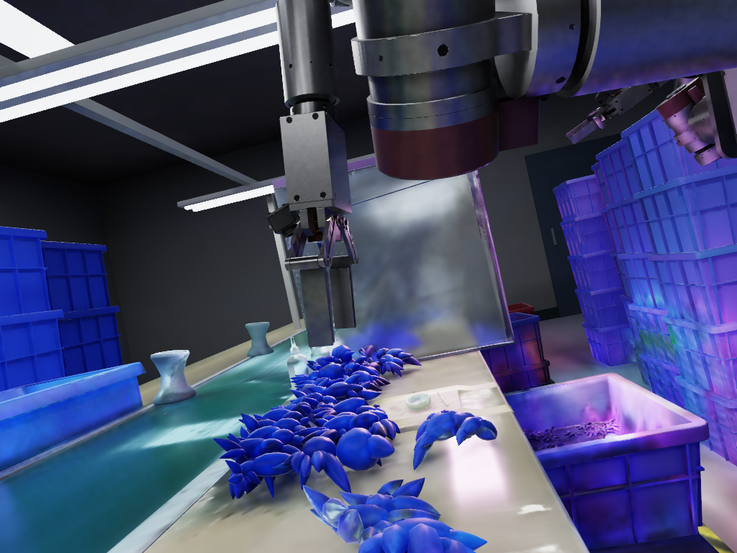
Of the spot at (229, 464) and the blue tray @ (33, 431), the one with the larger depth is the blue tray @ (33, 431).
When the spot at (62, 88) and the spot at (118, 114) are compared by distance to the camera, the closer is the spot at (62, 88).
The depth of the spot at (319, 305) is 0.411 m.
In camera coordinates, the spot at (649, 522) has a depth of 0.911 m.
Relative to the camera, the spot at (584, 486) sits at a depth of 0.921 m.
